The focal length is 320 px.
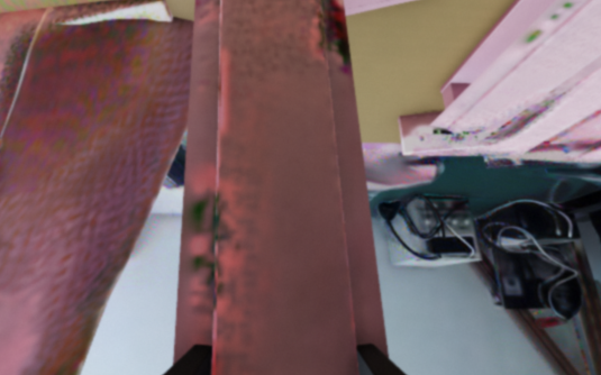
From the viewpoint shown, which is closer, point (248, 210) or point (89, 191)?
point (248, 210)

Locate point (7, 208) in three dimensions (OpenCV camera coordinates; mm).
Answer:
(-137, 10, 137)

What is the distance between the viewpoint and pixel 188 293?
0.088 meters

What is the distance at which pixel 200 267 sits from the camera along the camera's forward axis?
90 millimetres

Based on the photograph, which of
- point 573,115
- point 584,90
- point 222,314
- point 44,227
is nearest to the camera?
point 222,314

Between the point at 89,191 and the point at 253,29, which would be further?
the point at 89,191

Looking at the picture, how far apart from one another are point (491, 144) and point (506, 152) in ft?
0.080

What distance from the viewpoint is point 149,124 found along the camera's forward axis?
170 mm

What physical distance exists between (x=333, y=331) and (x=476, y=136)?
268 mm

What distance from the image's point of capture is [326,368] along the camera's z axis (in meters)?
0.080

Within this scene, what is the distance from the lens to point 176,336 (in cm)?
8.4

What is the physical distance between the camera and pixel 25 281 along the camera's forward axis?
0.430ft

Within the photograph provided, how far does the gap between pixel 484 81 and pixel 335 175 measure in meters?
0.163

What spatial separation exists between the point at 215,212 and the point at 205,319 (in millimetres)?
31

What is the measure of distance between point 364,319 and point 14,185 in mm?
168

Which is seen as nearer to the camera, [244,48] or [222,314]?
[222,314]

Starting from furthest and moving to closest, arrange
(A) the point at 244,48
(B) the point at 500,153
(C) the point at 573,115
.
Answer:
(B) the point at 500,153 > (C) the point at 573,115 > (A) the point at 244,48

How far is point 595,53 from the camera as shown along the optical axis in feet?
0.606

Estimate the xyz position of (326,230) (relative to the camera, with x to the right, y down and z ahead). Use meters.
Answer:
(0.007, 0.013, 0.092)

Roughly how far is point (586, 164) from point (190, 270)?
0.397 m

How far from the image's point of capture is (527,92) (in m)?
0.215

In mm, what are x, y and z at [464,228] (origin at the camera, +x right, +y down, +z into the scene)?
(398, 102, 802)

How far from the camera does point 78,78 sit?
161 mm
